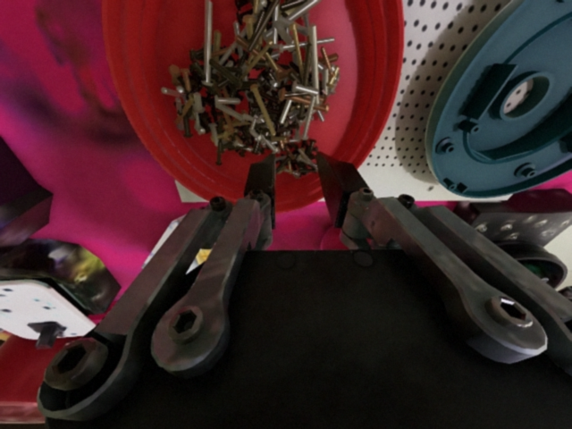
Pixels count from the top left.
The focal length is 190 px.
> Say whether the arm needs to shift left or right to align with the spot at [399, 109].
right
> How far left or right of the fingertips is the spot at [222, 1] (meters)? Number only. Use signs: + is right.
-0.036
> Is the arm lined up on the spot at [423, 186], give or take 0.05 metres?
Nope.
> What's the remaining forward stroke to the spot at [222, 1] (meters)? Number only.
0.008
